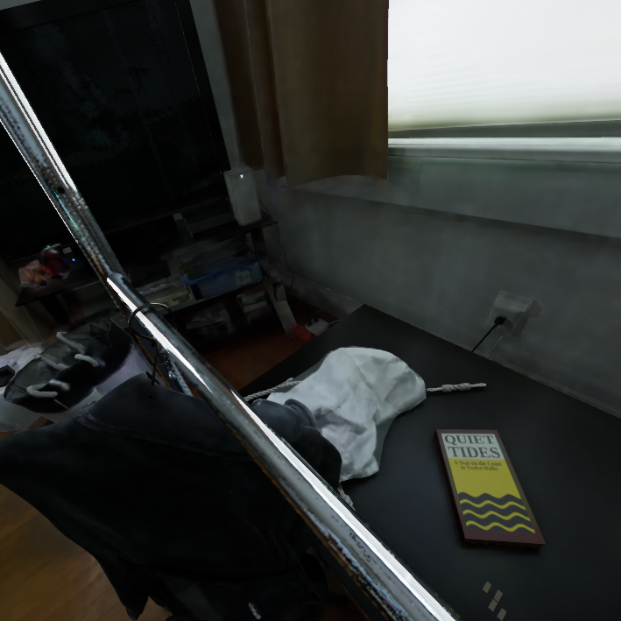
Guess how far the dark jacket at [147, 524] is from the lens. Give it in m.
0.364
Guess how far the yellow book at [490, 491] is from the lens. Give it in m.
0.459
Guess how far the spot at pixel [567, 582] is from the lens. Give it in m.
0.376
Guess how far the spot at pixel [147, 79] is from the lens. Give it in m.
1.086
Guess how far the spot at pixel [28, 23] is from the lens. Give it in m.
0.915
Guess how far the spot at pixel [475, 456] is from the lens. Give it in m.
0.509
